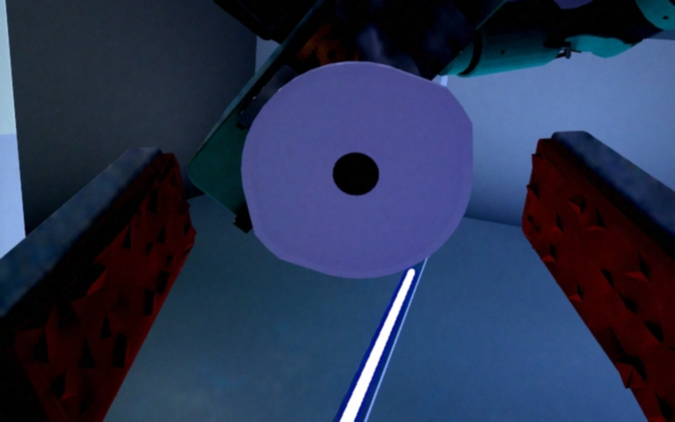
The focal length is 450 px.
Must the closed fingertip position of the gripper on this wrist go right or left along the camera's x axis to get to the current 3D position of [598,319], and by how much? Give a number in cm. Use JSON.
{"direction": "right", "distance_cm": 2.8}

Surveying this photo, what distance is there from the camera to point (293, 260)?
88mm

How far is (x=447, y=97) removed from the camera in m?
0.071

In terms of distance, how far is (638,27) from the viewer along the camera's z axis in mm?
407

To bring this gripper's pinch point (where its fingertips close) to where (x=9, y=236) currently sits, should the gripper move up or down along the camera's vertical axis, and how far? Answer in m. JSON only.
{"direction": "down", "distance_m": 0.022}

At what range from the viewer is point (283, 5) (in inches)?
5.30

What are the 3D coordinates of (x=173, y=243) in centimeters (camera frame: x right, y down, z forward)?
(-2.5, 0.5, 6.8)

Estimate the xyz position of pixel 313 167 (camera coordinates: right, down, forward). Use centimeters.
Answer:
(-0.4, -0.8, 8.3)

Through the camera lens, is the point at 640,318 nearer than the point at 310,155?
Yes

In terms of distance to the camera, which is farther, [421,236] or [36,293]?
[421,236]

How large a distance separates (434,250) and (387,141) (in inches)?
0.87

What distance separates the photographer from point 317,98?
0.076 metres

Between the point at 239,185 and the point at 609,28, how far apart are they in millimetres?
417

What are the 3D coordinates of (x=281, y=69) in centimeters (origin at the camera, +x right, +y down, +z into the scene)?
(-1.8, -4.5, 14.3)

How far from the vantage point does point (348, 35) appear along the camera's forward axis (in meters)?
0.150

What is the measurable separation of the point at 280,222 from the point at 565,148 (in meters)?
0.051

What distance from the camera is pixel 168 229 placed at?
66mm

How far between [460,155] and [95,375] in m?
0.061

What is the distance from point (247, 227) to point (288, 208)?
100 mm

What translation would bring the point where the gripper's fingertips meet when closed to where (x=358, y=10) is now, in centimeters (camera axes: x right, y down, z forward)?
(0.3, -5.7, 6.0)

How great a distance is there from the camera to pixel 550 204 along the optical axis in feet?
0.211

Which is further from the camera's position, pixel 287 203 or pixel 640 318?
pixel 287 203

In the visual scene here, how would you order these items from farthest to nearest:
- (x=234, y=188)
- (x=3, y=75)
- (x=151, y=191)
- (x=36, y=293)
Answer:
(x=3, y=75) > (x=234, y=188) > (x=151, y=191) > (x=36, y=293)

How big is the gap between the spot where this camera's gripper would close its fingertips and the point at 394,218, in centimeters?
1.6

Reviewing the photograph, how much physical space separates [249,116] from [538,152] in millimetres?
104

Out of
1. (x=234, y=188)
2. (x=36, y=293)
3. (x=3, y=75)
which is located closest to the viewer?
(x=36, y=293)

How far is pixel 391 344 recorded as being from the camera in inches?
47.00
